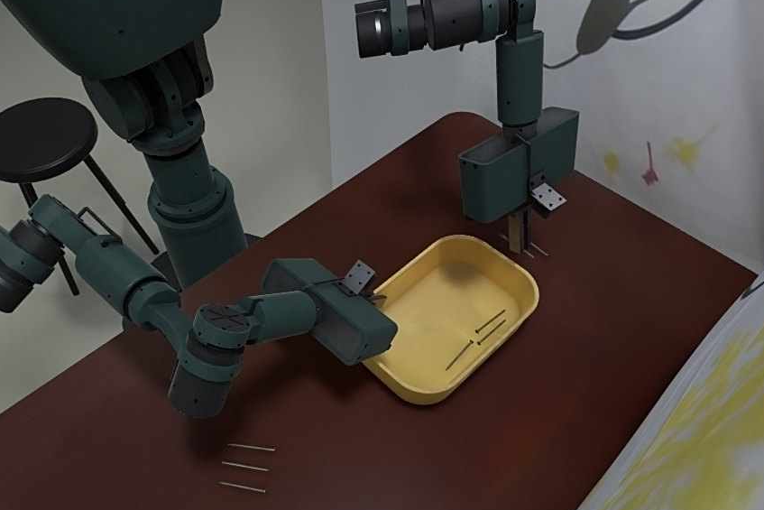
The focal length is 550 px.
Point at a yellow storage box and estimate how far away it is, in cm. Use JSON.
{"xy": [449, 271], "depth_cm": 81.5}
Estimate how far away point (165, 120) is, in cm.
84.1
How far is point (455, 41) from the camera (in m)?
0.54
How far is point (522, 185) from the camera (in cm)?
62.9
